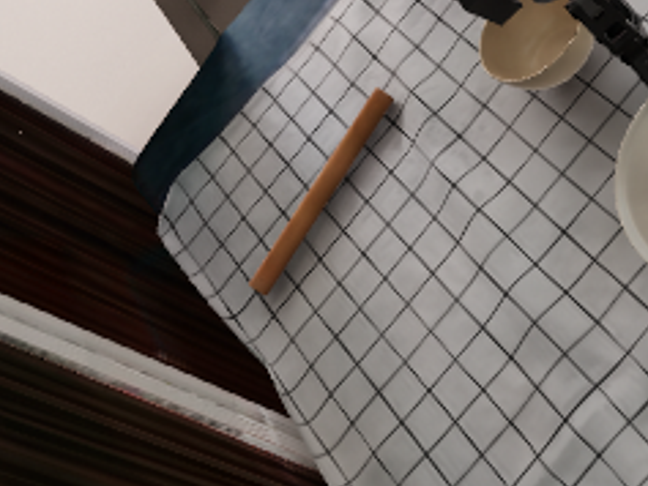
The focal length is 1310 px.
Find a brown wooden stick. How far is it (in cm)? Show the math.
Position in the image: (334, 173)
Edge pixels: (257, 291), (385, 92)
Size in pixels = √((385 - 257)² + (291 - 92)²) = 237 px
Actual size ≈ 24.9 cm
Distance = focal length × actual size / size in pixels = 1310 × 24.9 / 237 = 137.6 cm
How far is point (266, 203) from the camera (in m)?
1.46
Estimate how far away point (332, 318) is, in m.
1.32
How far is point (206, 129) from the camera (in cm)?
159.2
